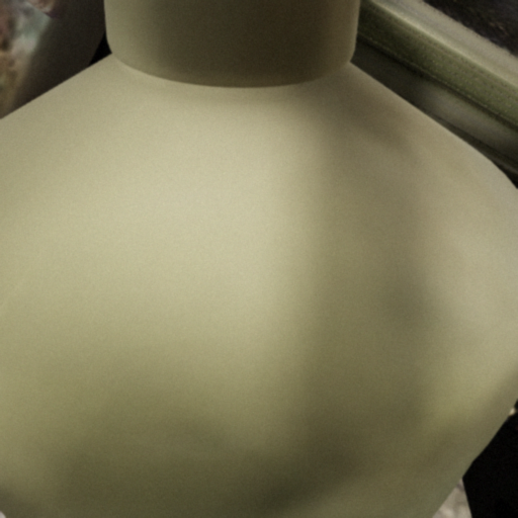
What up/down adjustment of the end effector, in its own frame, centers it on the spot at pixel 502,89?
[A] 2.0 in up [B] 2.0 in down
A
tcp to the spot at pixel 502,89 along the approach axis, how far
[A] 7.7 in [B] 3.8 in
B
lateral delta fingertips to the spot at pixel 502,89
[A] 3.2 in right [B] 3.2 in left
A
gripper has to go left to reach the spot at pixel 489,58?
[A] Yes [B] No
B
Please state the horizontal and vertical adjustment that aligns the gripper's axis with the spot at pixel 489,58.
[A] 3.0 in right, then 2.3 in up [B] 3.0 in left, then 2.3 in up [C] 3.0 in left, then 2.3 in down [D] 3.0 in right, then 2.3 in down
A
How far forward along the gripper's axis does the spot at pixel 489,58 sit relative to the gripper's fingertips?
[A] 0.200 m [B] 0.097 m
B
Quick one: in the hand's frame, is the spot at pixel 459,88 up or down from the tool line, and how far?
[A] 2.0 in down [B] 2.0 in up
B
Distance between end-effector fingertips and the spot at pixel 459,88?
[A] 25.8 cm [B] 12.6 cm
B
